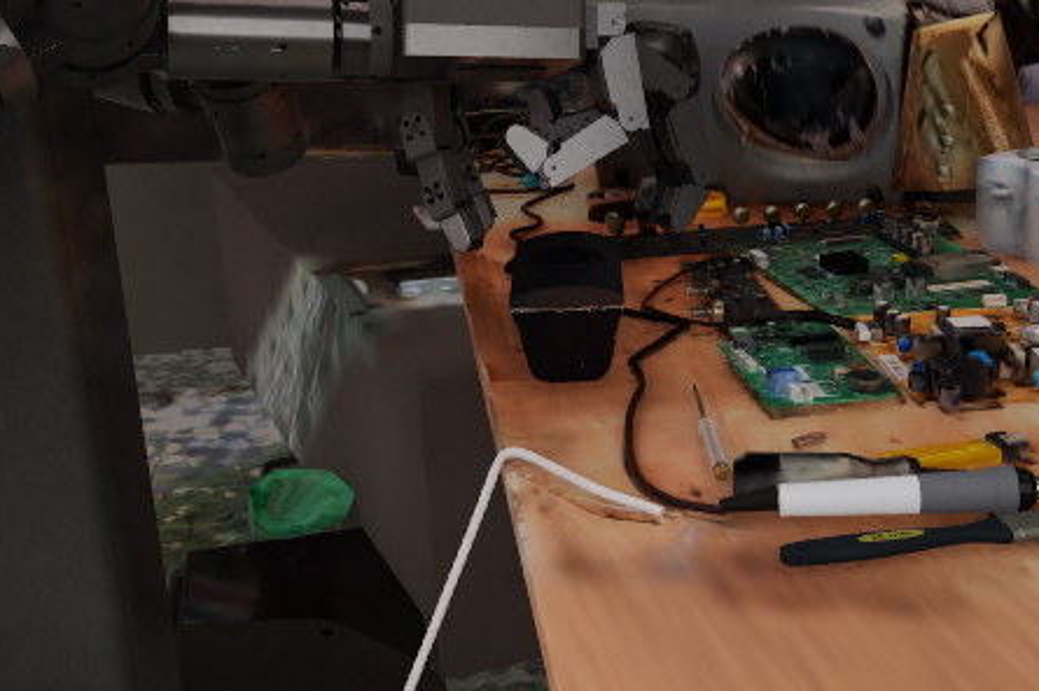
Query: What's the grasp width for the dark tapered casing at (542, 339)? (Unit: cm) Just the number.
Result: 5.7
